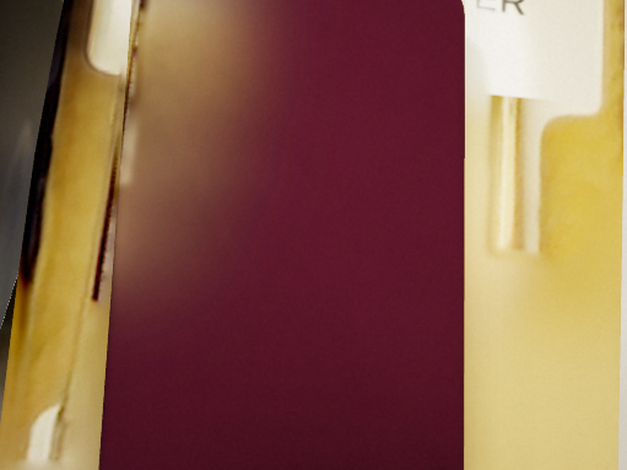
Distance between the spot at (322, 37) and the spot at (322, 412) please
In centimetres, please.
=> 7.8 cm.
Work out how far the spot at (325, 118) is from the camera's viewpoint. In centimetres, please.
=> 11.4 cm.
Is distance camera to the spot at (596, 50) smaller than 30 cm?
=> Yes.
